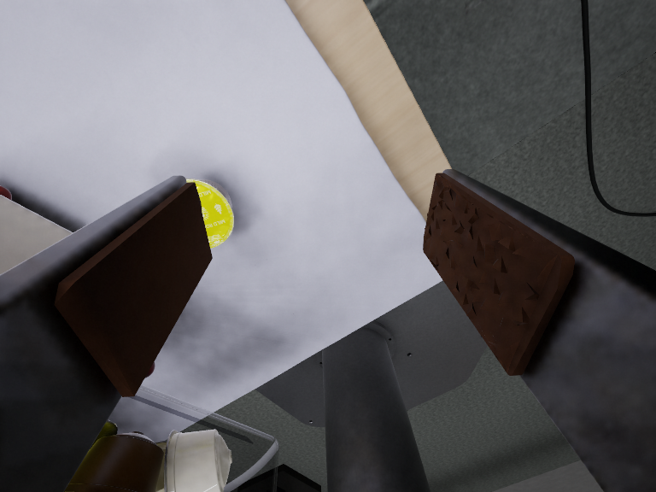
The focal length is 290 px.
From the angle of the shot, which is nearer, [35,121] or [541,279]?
[541,279]

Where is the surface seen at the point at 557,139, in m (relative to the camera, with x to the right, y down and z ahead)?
(0.678, -0.314, 0.859)

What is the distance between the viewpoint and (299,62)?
0.629 ft

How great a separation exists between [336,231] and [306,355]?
0.155 m

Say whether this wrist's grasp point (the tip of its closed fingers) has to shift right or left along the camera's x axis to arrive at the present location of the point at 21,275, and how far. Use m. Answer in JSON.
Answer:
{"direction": "left", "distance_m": 0.036}

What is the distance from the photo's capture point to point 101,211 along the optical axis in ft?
0.763

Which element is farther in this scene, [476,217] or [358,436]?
[358,436]

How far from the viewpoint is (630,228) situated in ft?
3.339

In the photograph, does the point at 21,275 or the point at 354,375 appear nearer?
the point at 21,275

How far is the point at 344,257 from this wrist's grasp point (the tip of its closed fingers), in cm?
17.9

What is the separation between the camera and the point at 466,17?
70.8 cm

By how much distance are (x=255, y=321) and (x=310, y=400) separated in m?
0.604

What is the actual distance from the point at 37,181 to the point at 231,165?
0.479 feet

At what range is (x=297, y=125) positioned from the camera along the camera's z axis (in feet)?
0.689

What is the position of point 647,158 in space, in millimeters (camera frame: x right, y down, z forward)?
(991, -271, 901)

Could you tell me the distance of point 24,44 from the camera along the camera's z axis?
0.180m

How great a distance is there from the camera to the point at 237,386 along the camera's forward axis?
13.41 inches

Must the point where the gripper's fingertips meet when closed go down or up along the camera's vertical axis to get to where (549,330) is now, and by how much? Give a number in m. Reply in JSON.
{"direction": "down", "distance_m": 0.022}

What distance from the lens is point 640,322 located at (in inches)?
1.31

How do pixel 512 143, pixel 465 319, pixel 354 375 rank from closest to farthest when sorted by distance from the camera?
pixel 354 375
pixel 465 319
pixel 512 143

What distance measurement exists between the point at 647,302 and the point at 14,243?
281 millimetres

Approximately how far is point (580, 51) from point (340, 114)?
941mm

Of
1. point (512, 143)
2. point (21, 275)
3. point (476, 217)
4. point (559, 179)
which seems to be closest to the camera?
point (21, 275)

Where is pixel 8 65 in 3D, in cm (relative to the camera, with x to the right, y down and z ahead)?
(-20.3, -11.5, 18.4)

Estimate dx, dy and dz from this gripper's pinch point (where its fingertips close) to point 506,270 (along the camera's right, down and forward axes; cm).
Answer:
(3.6, 1.3, -3.4)

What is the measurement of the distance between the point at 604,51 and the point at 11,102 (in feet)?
3.820

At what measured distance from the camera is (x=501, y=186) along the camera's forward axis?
3.017ft
